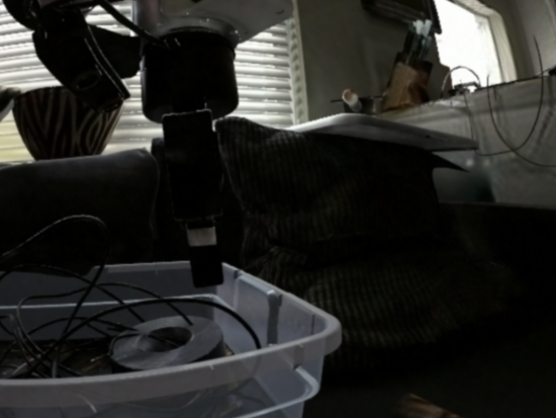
the dark grey pillow at x=370, y=229 depth estimate (cm): 48.2
which farther the white plastic lid at x=438, y=138 or the point at x=215, y=98: white plastic lid at x=438, y=138
the point at x=52, y=96 distance from viewpoint (cm): 53.5
camera-nearest of the point at x=301, y=182 and the point at x=137, y=181: point at x=301, y=182
